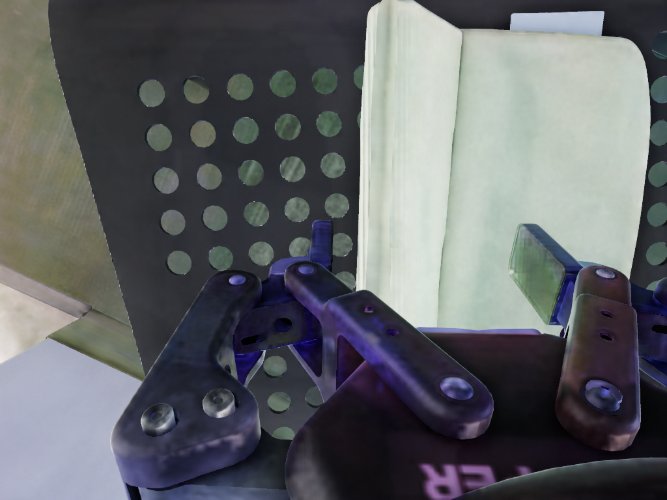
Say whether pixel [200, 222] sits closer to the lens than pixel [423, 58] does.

no

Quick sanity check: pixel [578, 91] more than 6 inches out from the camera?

yes

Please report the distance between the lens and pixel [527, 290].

6.0 inches

